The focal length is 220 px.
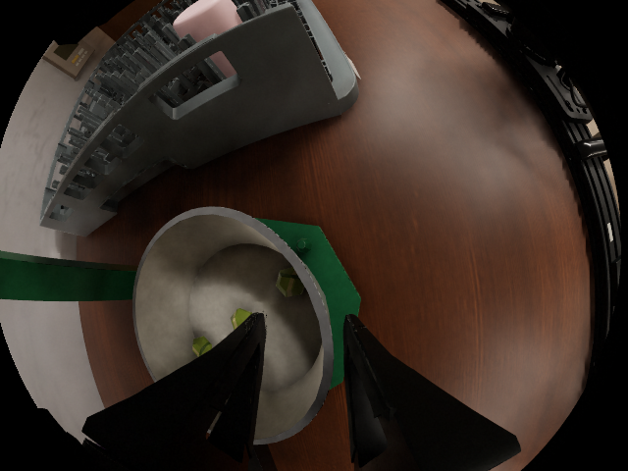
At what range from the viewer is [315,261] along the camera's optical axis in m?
0.145

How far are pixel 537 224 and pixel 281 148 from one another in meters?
0.221

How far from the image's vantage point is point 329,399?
13.5 centimetres

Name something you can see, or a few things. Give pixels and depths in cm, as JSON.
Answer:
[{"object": "gray dishwasher rack", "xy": [265, 47], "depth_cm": 9.4}]

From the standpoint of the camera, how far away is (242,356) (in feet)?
0.199

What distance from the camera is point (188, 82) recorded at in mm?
192

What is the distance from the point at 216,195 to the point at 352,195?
11.6 centimetres

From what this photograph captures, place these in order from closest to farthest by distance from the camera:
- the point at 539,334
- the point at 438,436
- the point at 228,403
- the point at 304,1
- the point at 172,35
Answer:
the point at 438,436
the point at 228,403
the point at 539,334
the point at 172,35
the point at 304,1

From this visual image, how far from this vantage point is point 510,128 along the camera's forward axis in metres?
0.128

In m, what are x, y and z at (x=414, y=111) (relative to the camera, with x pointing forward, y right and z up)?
(0.152, 0.082, 0.102)

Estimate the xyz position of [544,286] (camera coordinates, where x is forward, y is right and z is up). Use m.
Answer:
(0.106, 0.181, -0.040)

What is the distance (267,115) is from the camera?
0.498ft

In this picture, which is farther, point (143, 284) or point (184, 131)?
point (184, 131)

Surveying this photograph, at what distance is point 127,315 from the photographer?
0.197 m

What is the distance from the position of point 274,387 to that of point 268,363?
0.063 ft

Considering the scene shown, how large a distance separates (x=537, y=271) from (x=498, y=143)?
0.107 metres

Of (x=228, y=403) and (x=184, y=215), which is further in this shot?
(x=184, y=215)

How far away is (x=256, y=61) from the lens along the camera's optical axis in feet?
0.337
